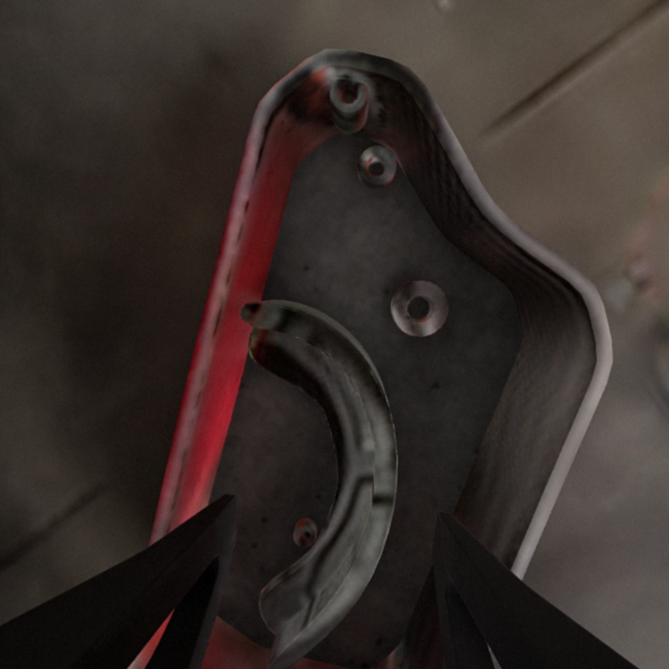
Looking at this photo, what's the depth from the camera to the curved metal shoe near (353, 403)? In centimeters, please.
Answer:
It's about 11.9 cm away.
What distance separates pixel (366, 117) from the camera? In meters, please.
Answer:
Close to 0.102 m.
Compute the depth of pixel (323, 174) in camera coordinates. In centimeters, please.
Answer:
13.2 cm, roughly.
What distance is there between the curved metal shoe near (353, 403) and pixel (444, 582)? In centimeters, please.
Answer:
Straight line: 4.9 cm.
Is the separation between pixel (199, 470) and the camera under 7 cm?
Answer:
no
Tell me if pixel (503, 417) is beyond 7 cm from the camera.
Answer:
yes
